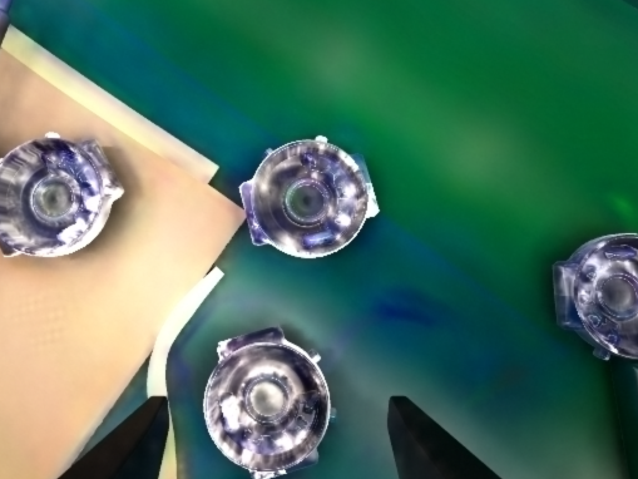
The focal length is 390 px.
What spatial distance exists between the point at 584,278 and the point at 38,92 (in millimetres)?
227

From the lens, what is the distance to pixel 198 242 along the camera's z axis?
15.0 cm

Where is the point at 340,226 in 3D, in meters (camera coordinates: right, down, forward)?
(0.006, -0.006, 0.151)

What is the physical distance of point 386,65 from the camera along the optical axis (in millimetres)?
164

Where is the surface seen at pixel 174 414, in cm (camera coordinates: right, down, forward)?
(-5.7, 6.6, 14.6)

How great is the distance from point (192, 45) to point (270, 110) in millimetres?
44

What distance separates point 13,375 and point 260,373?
9.5cm

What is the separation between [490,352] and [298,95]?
0.13 m

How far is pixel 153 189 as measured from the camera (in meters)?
0.15

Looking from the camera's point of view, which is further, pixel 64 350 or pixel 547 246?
pixel 547 246

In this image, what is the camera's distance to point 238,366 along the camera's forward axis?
147 mm

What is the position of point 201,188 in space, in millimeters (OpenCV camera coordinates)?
(-49, -21, 151)

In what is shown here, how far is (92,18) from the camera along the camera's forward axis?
0.503 feet

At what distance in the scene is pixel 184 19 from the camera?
0.16 metres

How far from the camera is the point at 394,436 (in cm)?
10.5

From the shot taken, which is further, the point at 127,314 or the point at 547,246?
the point at 547,246

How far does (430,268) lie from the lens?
160 millimetres

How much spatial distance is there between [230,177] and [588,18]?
0.16m

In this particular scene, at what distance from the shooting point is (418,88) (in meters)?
0.17

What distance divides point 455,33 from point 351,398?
15.4 cm
